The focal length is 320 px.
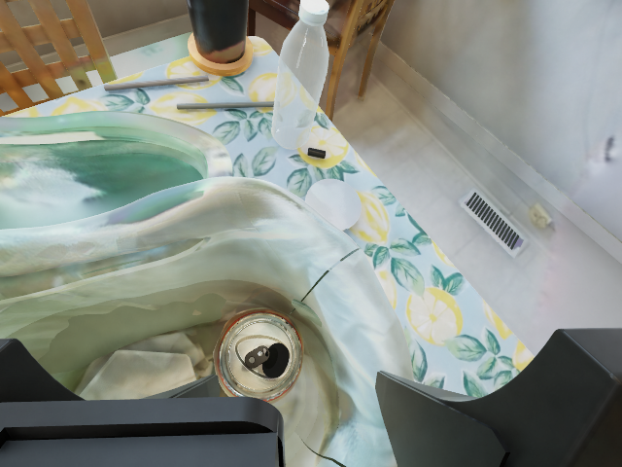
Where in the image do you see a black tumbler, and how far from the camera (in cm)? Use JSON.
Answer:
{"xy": [233, 52], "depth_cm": 47.7}

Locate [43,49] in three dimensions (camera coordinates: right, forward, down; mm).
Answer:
(-1018, 1220, -701)

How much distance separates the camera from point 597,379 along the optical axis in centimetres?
4.4

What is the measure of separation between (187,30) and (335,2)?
79.9 centimetres

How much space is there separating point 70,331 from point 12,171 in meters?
0.115

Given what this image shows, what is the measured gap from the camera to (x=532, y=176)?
1513 mm

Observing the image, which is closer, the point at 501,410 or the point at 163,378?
the point at 501,410

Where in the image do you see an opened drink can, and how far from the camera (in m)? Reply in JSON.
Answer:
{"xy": [261, 345], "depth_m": 0.214}

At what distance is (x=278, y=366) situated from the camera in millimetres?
213

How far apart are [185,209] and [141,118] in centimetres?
8.1

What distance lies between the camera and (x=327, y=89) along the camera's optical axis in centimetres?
155.0

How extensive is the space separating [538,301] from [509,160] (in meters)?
0.667

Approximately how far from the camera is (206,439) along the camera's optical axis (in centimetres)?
3.5

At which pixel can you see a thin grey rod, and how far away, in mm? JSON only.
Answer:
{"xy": [120, 87], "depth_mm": 448}

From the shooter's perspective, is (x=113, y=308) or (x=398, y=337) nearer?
(x=398, y=337)

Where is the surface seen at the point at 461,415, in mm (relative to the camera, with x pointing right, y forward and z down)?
(36, 78, 44)

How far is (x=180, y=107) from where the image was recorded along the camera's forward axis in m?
0.453

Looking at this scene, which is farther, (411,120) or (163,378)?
(411,120)

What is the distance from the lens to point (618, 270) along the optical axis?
1.461 metres

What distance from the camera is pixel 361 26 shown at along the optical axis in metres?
1.082

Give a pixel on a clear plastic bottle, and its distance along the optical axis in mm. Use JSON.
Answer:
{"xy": [302, 39], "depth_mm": 318}
